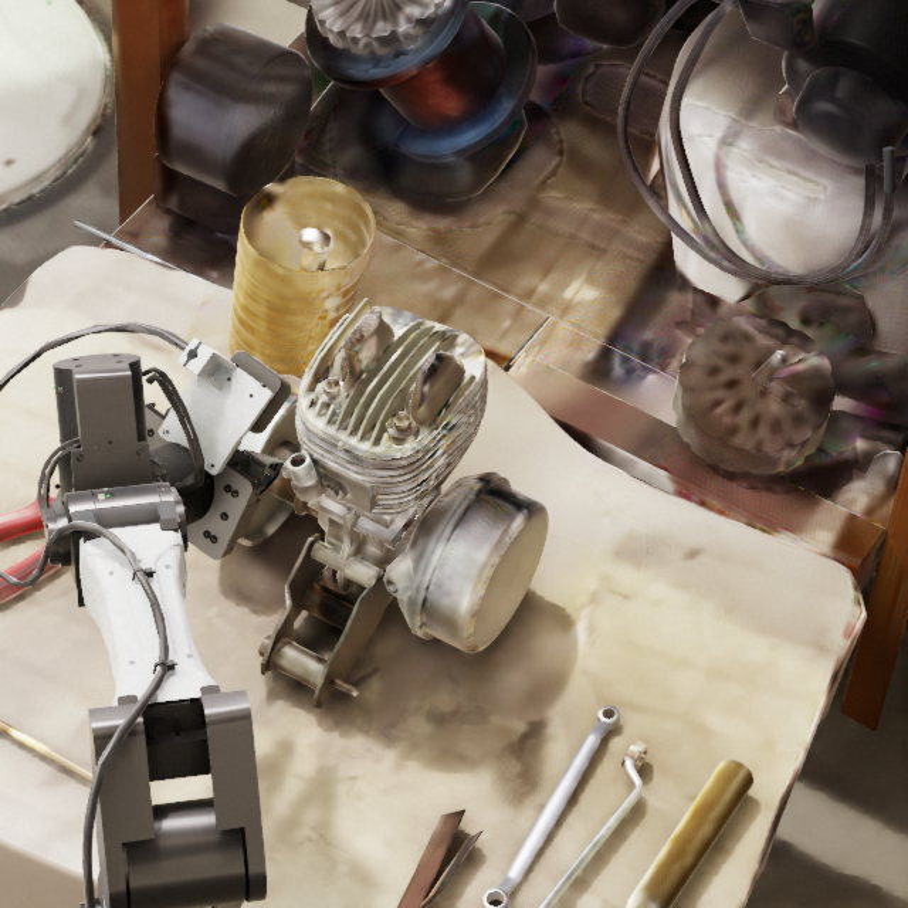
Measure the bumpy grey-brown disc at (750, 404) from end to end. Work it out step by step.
True span ≈ 13.5 cm
Edges: (734, 470), (773, 318)
Span in pixels = √((773 − 734)² + (470 − 318)²) = 157 px
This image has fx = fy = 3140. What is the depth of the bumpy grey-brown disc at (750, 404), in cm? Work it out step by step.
Distance = focal length × true span ÷ span in pixels = 3140 × 13.5 ÷ 157 = 270.0 cm
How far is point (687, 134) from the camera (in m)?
2.612
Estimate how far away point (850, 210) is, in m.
2.552
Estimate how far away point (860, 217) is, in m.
2.547
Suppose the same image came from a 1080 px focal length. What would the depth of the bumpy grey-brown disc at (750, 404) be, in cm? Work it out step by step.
Distance = focal length × true span ÷ span in pixels = 1080 × 13.5 ÷ 157 = 92.9 cm
